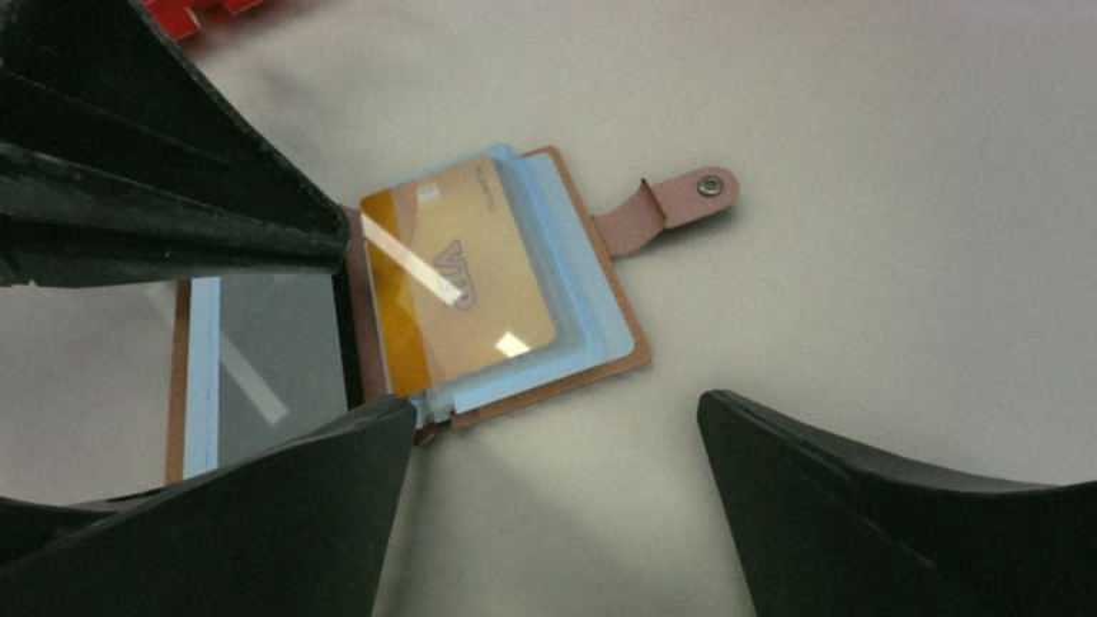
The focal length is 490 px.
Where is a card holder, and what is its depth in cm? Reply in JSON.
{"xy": [533, 244], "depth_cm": 16.8}
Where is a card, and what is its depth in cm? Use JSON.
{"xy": [392, 270], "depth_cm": 17.3}
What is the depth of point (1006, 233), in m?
0.171
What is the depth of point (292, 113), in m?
0.244
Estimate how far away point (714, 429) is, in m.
0.137
